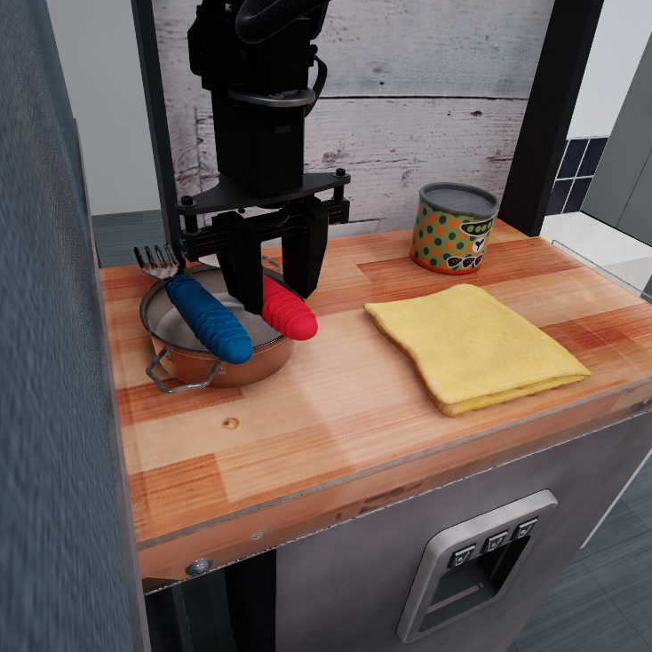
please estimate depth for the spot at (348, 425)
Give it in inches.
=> 10.5 inches
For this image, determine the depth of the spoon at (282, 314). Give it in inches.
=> 10.3 inches
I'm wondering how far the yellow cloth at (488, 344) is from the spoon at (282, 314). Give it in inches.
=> 5.7 inches
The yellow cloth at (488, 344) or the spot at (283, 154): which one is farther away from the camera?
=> the yellow cloth at (488, 344)
